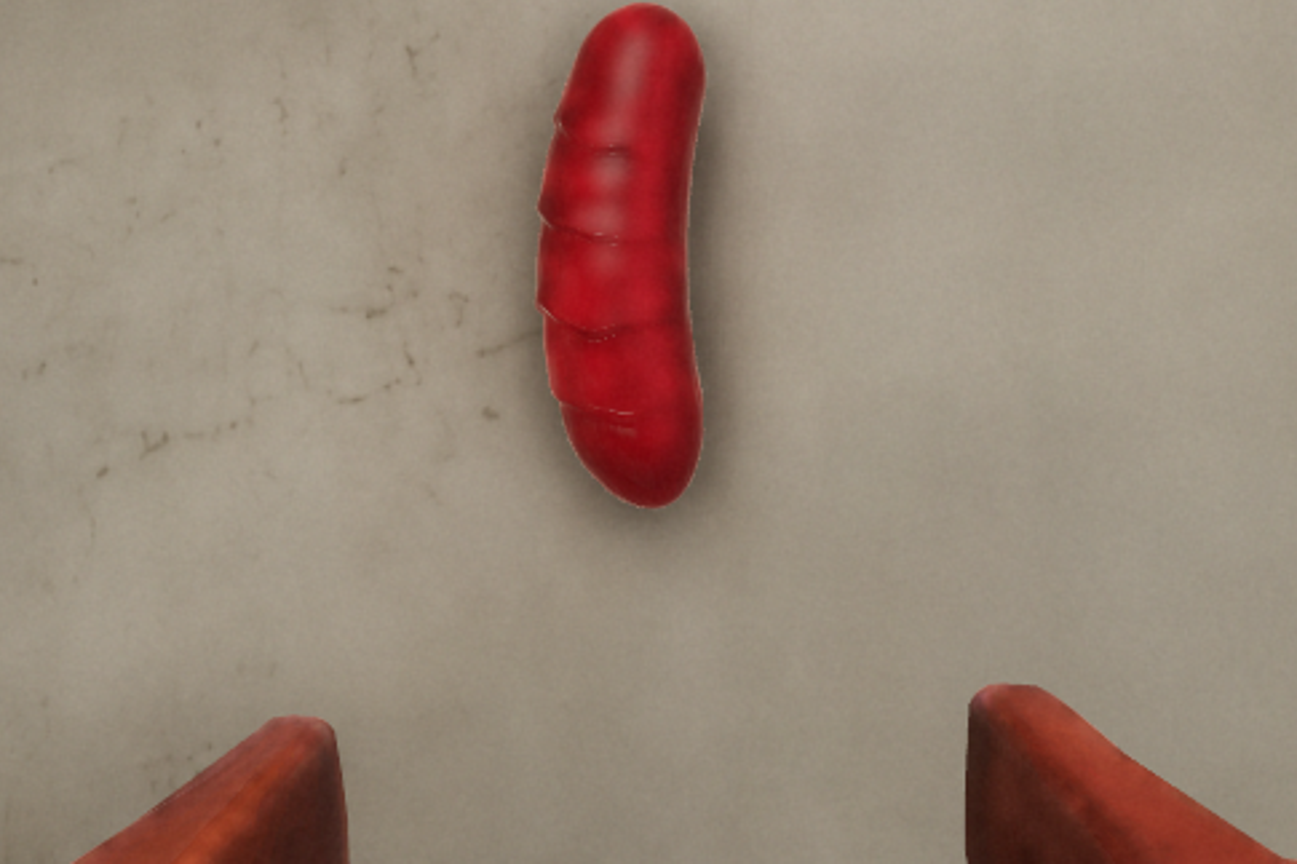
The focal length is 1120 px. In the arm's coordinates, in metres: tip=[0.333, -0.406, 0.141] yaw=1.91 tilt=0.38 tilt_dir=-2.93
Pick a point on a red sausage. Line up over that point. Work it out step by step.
Red sausage: pixel (608, 231)
Going straight down, the gripper lands at: (638, 664)
Gap right in the picture ≈ -0.004 m
Gap up in the picture ≈ 0.078 m
Picture right, in the arm's axes = (cos(yaw), sin(yaw)) = (cos(1.91), sin(1.91)) = (-0.333, 0.943)
Picture up, in the arm's axes = (-sin(yaw), cos(yaw)) = (-0.943, -0.333)
Move = gap right × picture right + gap up × picture up = -0.004 × (-0.333, 0.943) + 0.078 × (-0.943, -0.333) = (-0.072, -0.030) m
Goal = tip + move = (0.333, -0.406) + (-0.072, -0.030) = (0.261, -0.436) m
Length of the move = √((-0.072)² + (-0.030)²) = 0.078 m
Already lined up (within 0.02 m)? 0.078 ≥ 0.02, so no
